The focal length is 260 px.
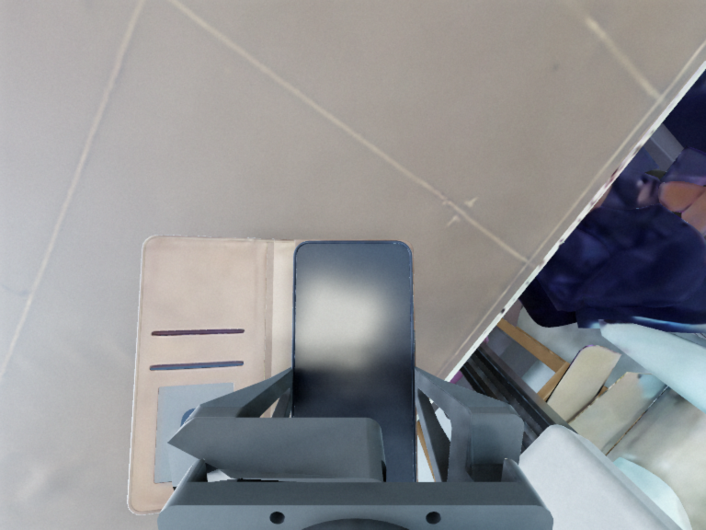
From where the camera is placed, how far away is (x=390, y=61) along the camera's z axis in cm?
29.0

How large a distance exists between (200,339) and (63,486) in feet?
1.762

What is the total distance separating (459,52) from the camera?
0.294 meters

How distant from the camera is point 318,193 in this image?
1.058ft

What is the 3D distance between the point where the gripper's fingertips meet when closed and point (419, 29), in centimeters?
36.2

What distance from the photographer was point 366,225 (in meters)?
0.339

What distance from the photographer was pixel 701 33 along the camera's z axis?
31.0cm

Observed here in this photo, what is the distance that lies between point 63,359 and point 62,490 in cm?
25.2

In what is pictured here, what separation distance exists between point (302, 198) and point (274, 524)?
0.301 m

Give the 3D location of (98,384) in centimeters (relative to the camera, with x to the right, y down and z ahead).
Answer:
(-36.6, 17.1, 36.8)

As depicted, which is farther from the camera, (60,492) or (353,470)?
(60,492)

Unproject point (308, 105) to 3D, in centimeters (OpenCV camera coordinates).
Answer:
(-5.2, -18.4, 29.5)

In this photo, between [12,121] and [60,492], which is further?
[60,492]

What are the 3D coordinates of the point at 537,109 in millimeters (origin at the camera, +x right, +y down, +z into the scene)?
(229, -194, 318)

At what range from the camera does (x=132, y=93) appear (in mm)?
278

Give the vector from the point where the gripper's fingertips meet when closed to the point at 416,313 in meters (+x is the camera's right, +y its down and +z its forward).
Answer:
(0.095, -0.002, 0.210)

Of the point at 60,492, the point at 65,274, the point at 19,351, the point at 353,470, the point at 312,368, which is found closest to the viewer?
the point at 353,470

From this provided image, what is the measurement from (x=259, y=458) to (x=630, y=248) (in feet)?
3.810

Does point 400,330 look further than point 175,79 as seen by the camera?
No

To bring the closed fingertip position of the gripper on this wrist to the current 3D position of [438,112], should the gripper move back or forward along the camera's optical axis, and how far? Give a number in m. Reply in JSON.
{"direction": "forward", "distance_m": 0.138}

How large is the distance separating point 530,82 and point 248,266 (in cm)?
38.6

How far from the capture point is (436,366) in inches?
16.16

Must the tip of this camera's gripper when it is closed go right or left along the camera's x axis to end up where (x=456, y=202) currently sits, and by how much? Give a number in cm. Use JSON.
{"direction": "right", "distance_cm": 13.7}

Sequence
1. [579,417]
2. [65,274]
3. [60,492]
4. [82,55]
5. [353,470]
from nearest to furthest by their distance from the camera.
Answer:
[353,470], [82,55], [65,274], [60,492], [579,417]

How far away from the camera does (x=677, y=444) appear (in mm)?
728

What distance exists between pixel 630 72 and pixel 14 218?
76.3 centimetres

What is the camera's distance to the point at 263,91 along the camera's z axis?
28.8 cm
